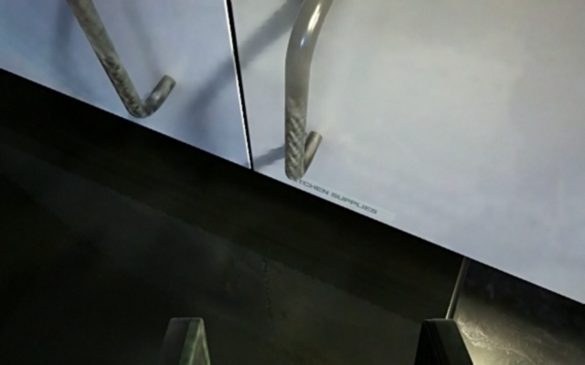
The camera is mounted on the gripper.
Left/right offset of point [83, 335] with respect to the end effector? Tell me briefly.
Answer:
It comes to 6.7 in left.
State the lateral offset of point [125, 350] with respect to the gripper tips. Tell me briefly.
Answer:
Something like 5.3 in left.
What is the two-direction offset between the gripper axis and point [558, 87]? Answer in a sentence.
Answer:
It's 3.1 in right and 1.6 in up in the gripper's frame.
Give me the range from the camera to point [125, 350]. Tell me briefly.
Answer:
That's 14.3 in.
